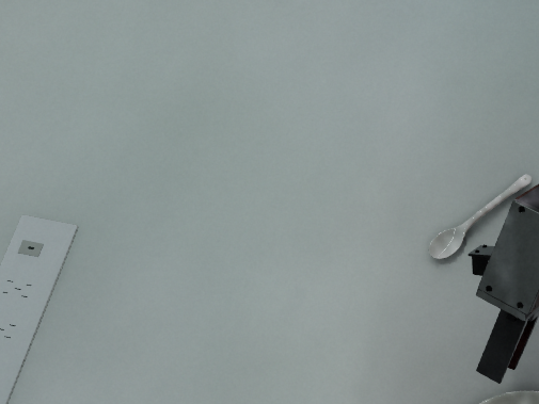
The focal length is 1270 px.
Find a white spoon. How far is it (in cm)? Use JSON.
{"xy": [443, 242], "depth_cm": 116.3}
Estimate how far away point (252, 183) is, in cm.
120.7
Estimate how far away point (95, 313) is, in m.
1.154
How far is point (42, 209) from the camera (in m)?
1.208
